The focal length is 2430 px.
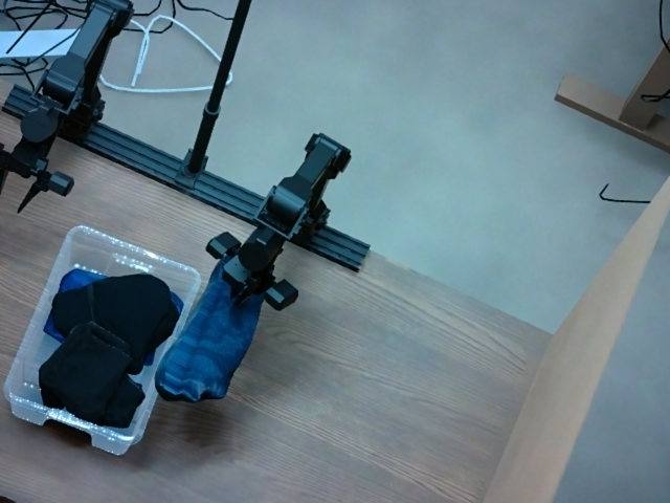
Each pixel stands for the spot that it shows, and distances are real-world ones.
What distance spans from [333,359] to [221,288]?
1.353 ft

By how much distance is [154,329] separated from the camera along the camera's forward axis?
4.699 meters

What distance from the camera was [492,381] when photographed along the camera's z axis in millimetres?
4911

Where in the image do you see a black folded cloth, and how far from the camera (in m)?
(99, 357), 4.641 m

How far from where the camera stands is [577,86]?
239.50 inches

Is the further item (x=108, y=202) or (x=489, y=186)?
(x=489, y=186)

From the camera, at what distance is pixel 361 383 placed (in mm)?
4857

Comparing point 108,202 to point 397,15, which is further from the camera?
point 397,15

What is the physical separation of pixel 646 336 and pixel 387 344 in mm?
1167

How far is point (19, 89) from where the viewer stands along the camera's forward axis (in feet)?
16.283

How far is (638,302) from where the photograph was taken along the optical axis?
5.908 m

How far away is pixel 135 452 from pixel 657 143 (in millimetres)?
1928

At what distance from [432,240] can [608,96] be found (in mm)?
614

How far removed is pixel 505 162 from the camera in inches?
236.08

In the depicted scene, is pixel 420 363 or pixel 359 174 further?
pixel 359 174

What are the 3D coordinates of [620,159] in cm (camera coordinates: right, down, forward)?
(71.1, -22.8, 606.1)

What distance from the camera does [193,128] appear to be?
19.275 feet

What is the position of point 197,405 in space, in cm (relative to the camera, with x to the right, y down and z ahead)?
(-27.0, 30.1, 477.3)
